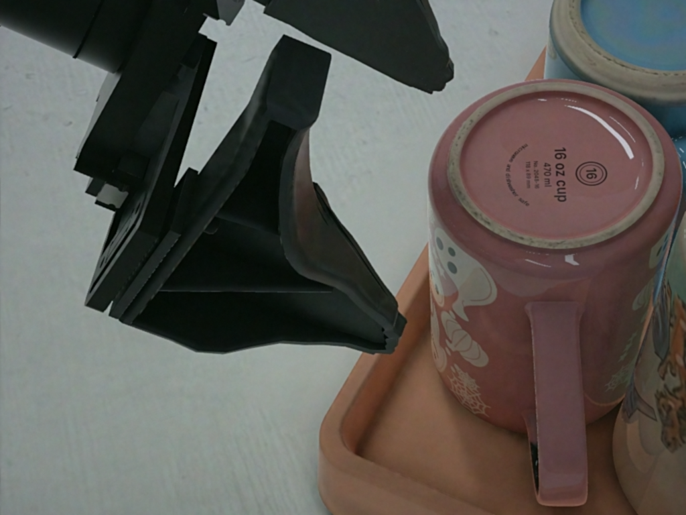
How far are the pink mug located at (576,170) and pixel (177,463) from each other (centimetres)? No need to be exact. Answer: Roughly 21 centimeters in a straight line.
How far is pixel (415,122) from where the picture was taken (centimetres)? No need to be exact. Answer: The camera is 63 centimeters from pixel (415,122).
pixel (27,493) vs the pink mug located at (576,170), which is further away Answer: I think pixel (27,493).
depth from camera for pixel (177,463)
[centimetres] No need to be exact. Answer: About 53 centimeters from the camera.
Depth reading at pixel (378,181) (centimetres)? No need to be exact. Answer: Depth: 61 centimeters.
